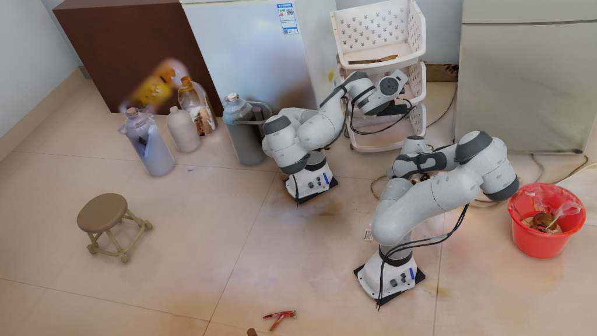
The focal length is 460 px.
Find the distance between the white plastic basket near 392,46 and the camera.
2.03 metres
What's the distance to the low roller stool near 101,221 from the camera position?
1.91 metres
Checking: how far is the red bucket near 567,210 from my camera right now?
1.58 metres
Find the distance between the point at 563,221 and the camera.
1.67 metres
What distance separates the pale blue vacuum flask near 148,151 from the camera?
2.27 metres
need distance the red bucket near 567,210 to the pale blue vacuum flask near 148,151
1.82 metres
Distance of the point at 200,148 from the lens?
2.50 metres
